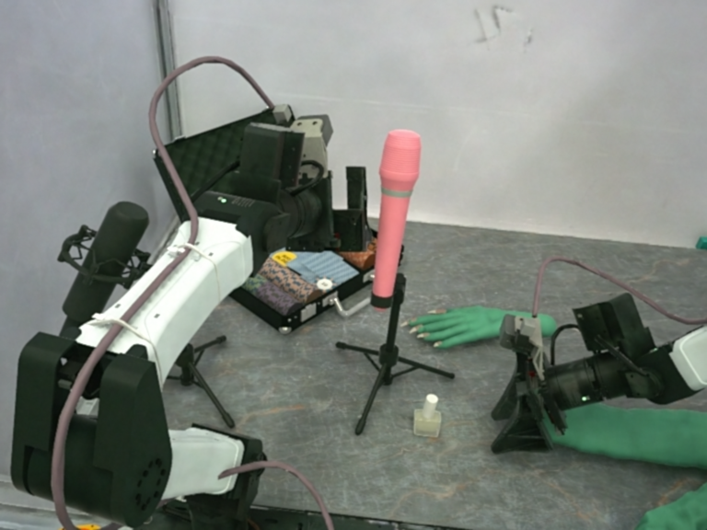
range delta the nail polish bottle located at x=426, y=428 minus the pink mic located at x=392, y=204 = 13.2cm.
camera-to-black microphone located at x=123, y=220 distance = 79.4cm.
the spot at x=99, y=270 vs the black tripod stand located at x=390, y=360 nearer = The spot at x=99, y=270.
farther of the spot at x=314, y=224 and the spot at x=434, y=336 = The spot at x=434, y=336.
